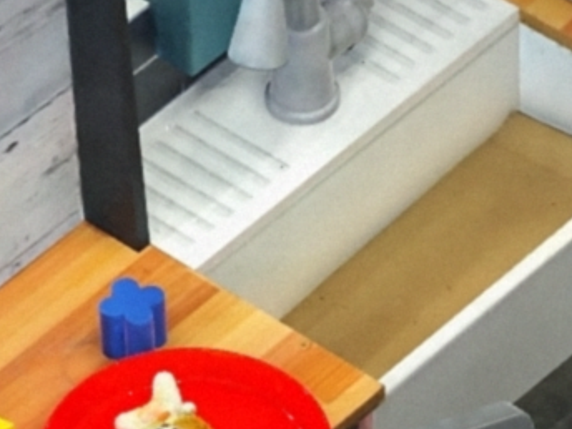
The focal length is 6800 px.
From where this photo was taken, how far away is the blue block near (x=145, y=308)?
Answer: 4.3 meters
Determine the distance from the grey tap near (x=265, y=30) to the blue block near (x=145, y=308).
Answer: 0.2 meters
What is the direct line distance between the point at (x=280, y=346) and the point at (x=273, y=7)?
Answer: 0.2 meters
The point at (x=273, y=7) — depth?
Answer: 4.3 meters
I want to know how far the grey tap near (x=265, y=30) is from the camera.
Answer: 4.3 meters
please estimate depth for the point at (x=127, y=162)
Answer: 4.3 meters
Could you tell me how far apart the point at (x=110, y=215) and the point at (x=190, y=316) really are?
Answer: 0.1 meters
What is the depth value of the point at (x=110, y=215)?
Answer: 4.4 meters
